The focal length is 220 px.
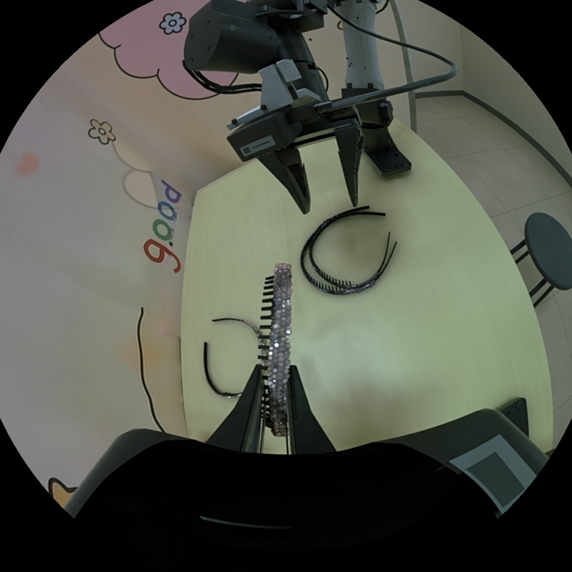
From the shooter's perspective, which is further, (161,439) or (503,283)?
(503,283)

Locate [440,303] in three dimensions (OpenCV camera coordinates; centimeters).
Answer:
(21.5, 2.4, 24.8)

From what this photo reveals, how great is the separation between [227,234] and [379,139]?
385 millimetres

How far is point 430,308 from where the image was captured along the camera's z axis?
25.2 centimetres

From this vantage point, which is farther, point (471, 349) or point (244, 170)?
point (244, 170)

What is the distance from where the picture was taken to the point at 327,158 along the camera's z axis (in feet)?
1.47

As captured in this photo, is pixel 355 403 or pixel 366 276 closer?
pixel 355 403

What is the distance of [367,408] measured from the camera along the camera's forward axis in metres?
0.24

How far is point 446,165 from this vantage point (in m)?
0.32

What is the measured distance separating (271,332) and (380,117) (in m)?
0.40

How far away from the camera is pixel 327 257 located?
346 mm

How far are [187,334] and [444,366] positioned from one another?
447 mm

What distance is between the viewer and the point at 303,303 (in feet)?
1.09

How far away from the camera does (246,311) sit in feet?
1.21

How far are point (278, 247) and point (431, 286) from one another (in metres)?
0.27

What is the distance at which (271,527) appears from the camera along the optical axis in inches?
1.29

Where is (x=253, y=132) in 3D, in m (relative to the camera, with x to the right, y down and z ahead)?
(-0.020, -0.096, 0.111)

